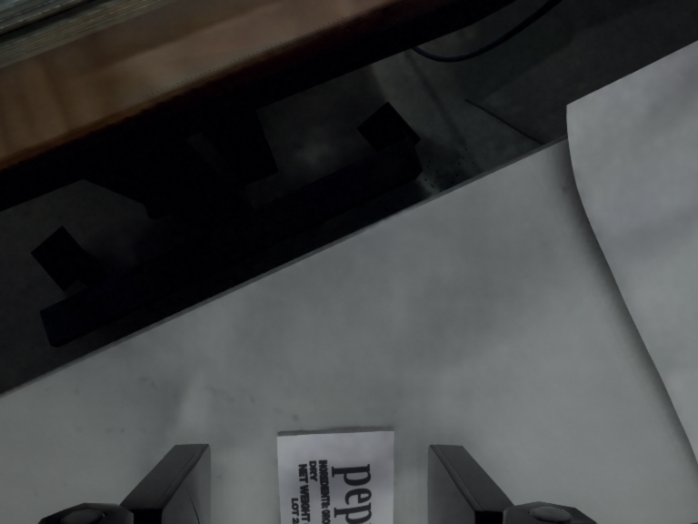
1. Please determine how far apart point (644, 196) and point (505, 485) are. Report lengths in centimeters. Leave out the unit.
7.0
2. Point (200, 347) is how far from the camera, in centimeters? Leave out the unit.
13.1
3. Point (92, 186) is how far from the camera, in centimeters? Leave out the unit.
98.1
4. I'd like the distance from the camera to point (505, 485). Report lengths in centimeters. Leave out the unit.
13.2
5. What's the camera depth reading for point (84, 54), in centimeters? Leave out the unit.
23.2
